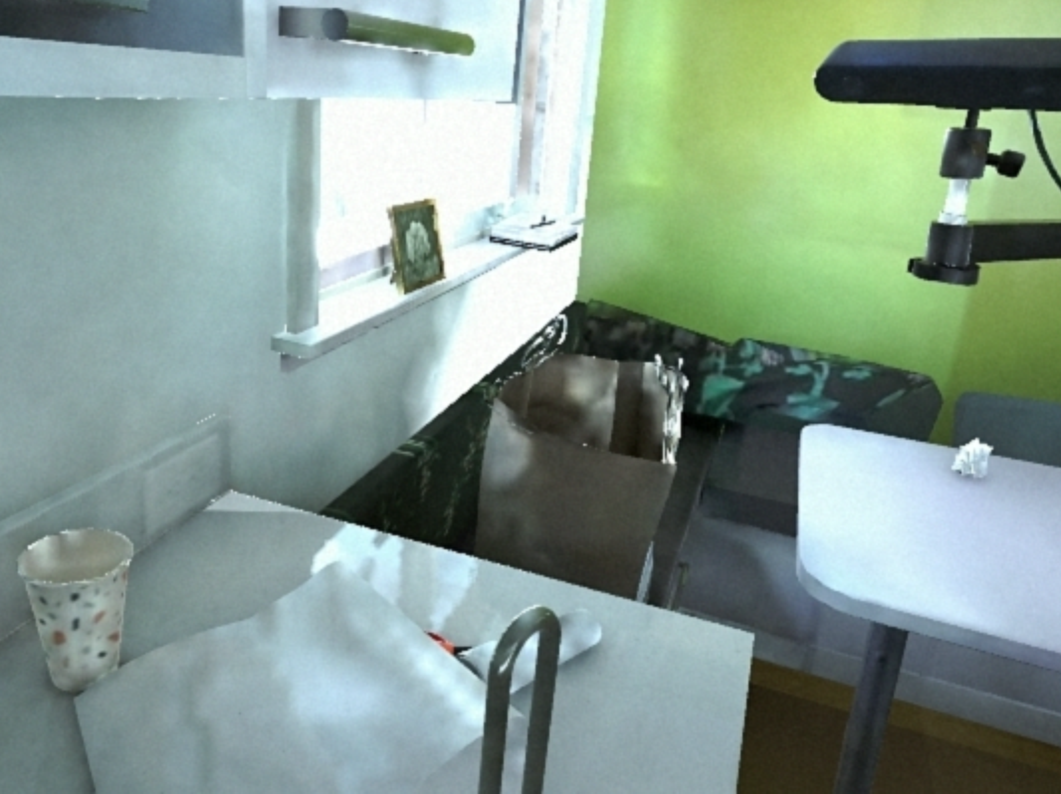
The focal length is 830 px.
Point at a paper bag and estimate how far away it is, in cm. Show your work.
Position in the image: (596, 460)
Edge pixels: (488, 434), (674, 474)
Size in pixels = √((674 − 488)² + (474 − 434)²) = 190 px
Physical size ≈ 23.2 cm
Depth = focal length × physical size ÷ size in pixels = 830 × 23.2 ÷ 190 = 101.3 cm
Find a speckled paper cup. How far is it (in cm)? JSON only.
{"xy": [78, 625], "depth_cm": 67.6}
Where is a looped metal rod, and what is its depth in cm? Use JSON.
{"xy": [542, 701], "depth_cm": 34.6}
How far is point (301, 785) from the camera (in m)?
0.574
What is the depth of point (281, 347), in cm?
112.6
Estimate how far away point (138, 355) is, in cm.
89.5
